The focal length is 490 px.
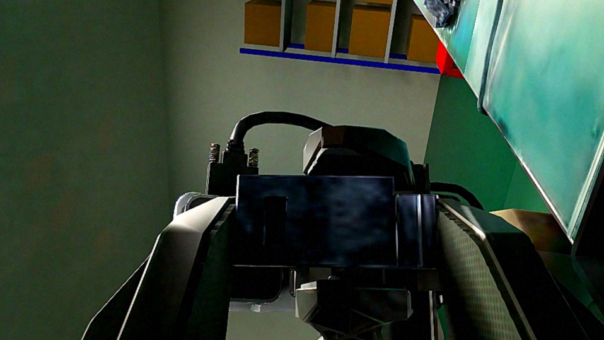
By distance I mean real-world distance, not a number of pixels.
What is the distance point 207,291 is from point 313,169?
5.9 cm

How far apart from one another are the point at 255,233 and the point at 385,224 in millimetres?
27

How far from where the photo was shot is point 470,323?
3.15 inches

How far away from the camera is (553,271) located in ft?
4.84

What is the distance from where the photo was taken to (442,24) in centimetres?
63.5

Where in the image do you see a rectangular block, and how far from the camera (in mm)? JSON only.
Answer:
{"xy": [376, 228], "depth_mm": 100}

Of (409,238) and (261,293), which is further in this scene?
(261,293)

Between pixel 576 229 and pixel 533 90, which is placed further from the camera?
pixel 533 90

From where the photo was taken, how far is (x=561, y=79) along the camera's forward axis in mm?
281

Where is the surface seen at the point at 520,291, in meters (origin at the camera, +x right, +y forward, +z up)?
(0.030, 0.067, -0.017)

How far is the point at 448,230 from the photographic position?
0.305ft

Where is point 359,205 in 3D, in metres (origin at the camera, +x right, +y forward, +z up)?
(0.012, 0.101, -0.007)

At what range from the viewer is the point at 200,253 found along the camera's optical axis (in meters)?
0.07

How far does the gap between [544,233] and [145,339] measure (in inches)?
64.71

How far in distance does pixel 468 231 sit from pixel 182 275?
4.7cm

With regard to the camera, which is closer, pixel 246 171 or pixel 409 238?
pixel 409 238

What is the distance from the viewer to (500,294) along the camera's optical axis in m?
0.07

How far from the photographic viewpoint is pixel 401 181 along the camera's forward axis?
0.14 metres
